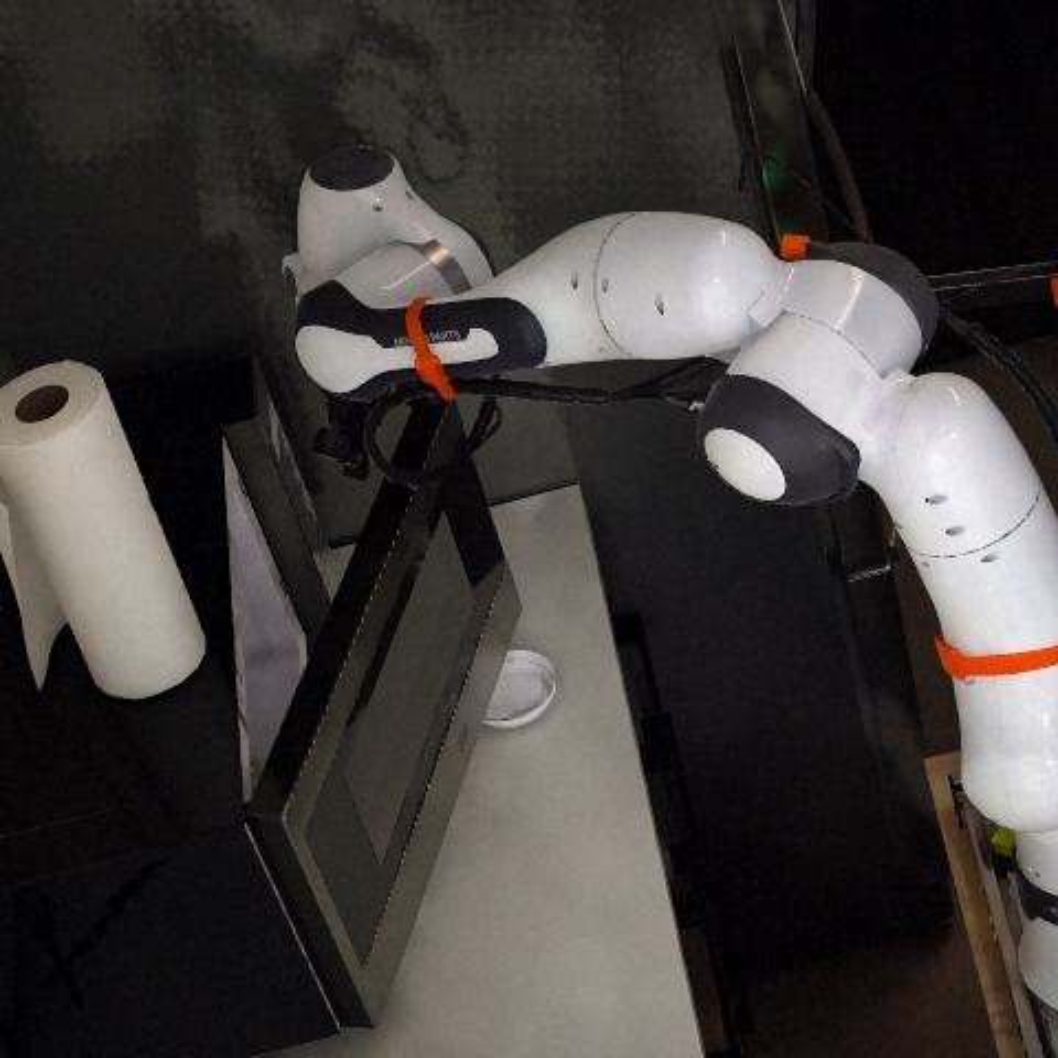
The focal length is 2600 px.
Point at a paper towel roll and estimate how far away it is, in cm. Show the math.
Location: (56, 461)
Edges: (6, 566), (151, 509)
Size in pixels = sqrt((151 - 6)^2 + (566 - 509)^2) = 156 px
Real size: about 12.0 cm
Depth = focal length * real size / size in pixels = 2600 * 12.0 / 156 = 200.0 cm
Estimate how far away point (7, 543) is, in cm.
201.2
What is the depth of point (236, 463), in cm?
243.2
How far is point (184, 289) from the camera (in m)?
2.484
